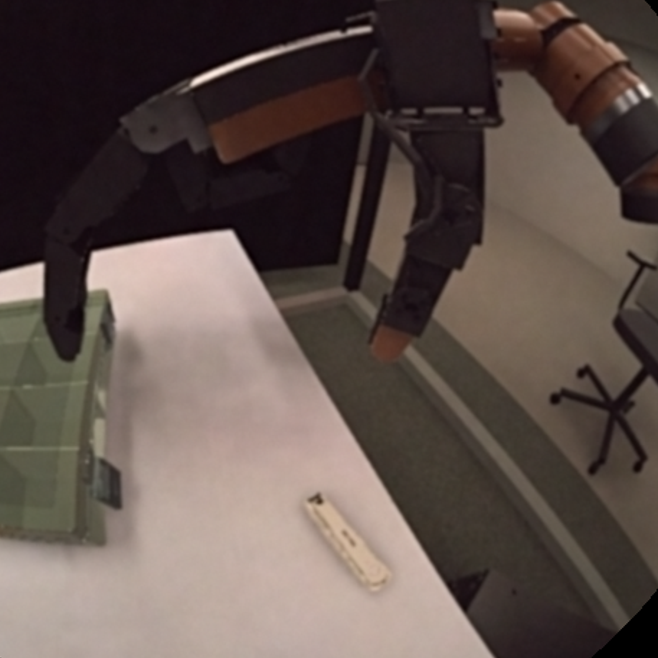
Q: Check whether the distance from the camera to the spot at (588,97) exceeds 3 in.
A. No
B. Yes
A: B. Yes
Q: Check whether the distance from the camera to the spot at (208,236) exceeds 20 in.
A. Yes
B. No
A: B. No
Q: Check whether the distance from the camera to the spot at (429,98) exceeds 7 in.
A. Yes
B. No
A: B. No
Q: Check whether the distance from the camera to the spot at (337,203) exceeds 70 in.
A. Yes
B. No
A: B. No
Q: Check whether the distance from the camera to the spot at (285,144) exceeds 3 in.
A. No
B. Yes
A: B. Yes
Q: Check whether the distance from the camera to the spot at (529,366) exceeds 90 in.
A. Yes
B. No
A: B. No
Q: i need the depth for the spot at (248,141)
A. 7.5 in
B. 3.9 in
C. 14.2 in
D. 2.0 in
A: B. 3.9 in
